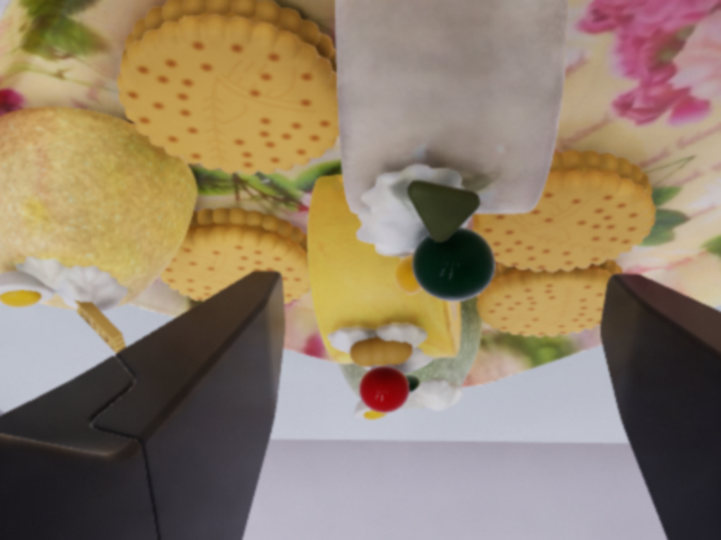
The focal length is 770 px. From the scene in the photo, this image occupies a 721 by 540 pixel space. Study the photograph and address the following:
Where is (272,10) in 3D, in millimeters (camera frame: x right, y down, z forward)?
(-17, -51, 151)

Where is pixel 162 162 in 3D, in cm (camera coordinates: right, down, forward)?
(-4.9, -2.6, 19.0)

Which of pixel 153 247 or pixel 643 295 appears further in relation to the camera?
pixel 153 247

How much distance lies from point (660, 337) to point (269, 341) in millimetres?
48

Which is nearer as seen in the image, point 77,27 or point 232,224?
point 77,27

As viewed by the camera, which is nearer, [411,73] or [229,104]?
[411,73]

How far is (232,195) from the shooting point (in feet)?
0.708

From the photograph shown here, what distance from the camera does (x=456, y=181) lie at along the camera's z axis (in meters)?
0.123

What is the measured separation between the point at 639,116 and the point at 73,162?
0.433 feet

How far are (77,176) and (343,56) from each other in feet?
0.291

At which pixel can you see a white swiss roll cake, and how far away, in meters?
(429,138), 0.120 meters

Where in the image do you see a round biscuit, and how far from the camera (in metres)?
[218,43], 0.148 metres

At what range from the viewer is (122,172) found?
18.2 cm

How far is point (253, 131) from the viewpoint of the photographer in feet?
0.565

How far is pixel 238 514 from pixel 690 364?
0.054 metres

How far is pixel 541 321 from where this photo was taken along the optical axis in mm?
262

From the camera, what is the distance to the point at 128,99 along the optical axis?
0.538ft

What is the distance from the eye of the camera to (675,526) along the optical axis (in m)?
0.089

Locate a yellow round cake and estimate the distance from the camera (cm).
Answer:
(87, 229), 17.8 cm

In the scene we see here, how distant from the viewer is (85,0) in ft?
0.508
